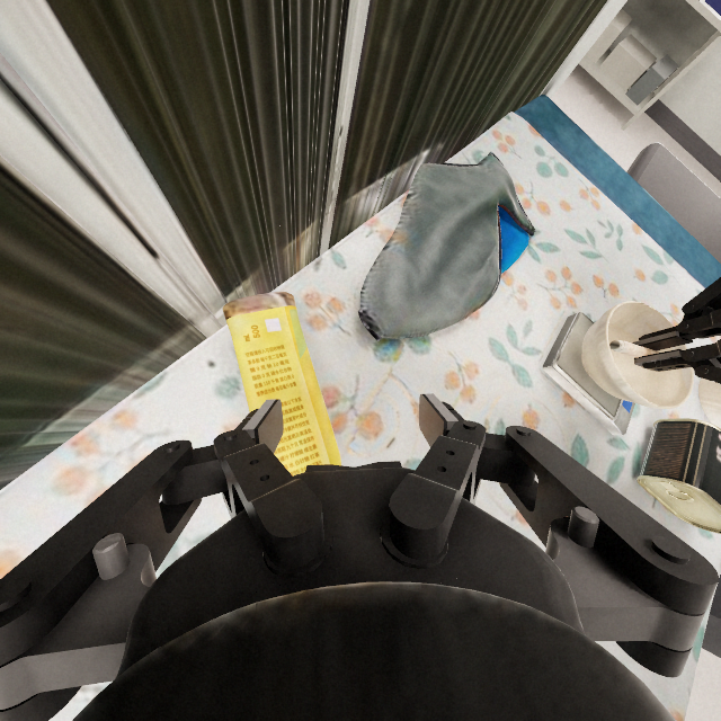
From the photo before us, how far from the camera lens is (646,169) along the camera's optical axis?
0.93 metres

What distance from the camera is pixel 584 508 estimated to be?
0.06 m

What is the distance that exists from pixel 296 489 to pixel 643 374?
43.8 centimetres

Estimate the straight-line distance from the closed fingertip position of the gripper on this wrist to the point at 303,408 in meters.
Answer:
0.06

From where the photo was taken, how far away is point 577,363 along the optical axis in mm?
317

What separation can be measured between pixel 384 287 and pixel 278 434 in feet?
0.67

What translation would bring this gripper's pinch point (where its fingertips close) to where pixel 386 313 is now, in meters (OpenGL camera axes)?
(0.033, 0.078, -0.117)

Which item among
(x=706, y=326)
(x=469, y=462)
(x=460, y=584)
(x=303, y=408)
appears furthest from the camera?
(x=706, y=326)

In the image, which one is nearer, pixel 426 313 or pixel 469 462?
pixel 469 462

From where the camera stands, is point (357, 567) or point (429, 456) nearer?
point (357, 567)

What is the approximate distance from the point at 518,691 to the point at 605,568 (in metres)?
0.06

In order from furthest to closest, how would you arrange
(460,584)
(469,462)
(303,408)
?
1. (303,408)
2. (469,462)
3. (460,584)

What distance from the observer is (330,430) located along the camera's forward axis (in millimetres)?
195

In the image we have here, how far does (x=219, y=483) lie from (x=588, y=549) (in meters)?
0.11

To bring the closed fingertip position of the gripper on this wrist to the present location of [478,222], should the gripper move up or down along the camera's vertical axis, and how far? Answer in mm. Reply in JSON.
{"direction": "up", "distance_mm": 206}

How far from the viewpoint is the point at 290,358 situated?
0.20 metres

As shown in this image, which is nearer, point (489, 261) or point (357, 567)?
point (357, 567)

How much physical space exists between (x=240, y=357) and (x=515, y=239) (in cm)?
39.7

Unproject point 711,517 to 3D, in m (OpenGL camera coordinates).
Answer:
(0.390, -0.174, -0.284)

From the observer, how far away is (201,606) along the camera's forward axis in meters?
0.04

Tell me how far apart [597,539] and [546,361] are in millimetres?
321

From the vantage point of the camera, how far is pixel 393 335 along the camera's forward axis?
0.27 m

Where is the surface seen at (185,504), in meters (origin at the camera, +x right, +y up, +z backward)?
(-0.063, -0.052, -0.092)

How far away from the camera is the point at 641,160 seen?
967 mm

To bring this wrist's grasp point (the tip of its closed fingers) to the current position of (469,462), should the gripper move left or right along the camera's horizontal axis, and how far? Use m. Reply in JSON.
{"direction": "right", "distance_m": 0.036}

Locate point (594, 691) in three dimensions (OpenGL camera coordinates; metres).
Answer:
(0.018, -0.025, -0.020)

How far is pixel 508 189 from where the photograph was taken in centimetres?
35.3
